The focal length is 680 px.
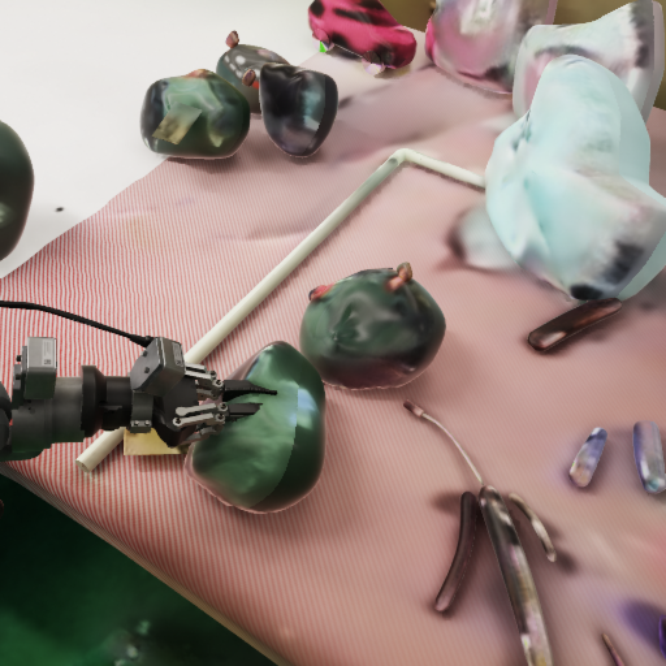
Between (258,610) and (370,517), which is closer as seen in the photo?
(258,610)

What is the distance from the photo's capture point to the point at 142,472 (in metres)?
0.775

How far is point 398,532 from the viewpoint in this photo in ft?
2.460

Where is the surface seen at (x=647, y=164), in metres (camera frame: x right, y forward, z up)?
(0.496, 1.067, 0.266)

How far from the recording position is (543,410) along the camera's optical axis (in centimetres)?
88.4

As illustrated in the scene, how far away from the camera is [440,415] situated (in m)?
0.865

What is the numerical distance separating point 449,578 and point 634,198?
1.901ft

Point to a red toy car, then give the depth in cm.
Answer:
(351, 31), 146.1 cm

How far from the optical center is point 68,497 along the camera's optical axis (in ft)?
2.469

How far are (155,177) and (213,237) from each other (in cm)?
19.2

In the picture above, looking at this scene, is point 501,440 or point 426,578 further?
point 501,440

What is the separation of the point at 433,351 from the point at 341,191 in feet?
1.453

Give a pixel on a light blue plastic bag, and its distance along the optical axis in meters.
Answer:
[540, 174], 1.029 meters

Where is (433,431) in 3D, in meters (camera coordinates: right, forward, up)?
(0.126, 0.847, -0.123)

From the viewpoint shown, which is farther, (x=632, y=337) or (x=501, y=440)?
(x=632, y=337)

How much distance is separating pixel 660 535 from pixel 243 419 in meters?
0.494

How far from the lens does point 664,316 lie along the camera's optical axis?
1.026 metres

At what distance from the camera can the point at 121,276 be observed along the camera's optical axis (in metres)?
0.992

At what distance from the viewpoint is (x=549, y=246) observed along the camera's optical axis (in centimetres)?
100.8
